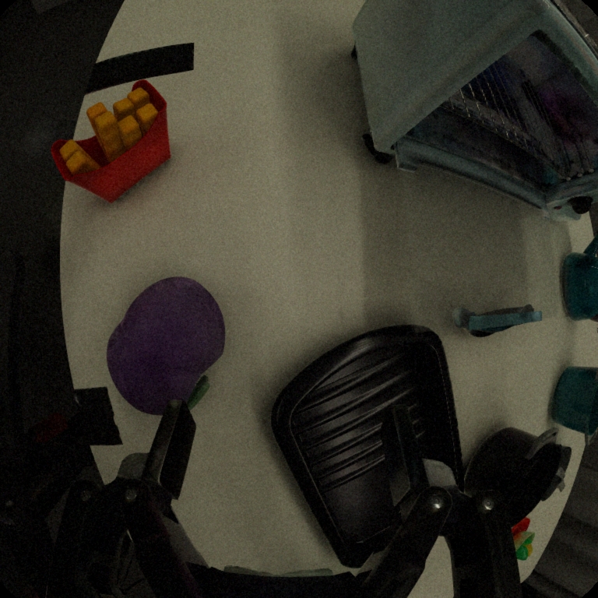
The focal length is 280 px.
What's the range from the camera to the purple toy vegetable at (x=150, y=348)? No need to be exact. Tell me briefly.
Around 13cm.
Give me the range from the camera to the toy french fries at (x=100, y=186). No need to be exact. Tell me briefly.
It's roughly 15cm from the lens.
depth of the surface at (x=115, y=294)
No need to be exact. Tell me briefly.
Around 18cm.
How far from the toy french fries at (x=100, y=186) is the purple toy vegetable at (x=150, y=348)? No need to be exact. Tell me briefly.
About 11cm.
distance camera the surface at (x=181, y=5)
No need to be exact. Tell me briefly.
Around 19cm.
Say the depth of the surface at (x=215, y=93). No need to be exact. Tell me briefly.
Its depth is about 20cm.
